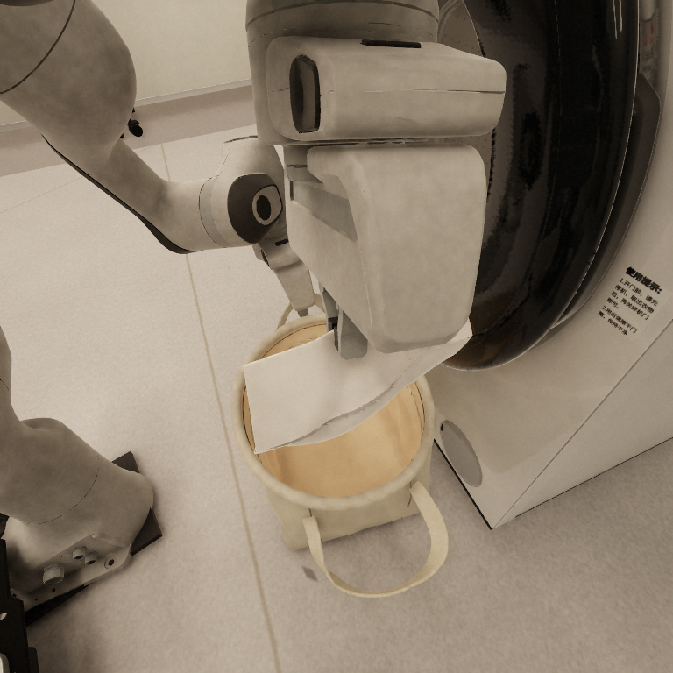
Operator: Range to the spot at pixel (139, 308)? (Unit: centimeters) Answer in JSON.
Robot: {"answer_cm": 95.8}
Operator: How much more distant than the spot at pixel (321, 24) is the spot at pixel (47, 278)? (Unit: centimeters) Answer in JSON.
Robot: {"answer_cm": 92.7}
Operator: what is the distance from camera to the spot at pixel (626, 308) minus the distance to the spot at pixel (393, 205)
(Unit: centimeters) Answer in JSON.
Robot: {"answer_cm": 13.2}
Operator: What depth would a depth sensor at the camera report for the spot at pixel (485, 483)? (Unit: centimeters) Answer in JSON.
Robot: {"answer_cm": 52.8}
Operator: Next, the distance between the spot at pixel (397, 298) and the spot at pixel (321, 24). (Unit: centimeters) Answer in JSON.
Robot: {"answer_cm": 10.8}
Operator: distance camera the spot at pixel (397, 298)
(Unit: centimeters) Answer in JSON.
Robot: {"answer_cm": 13.1}
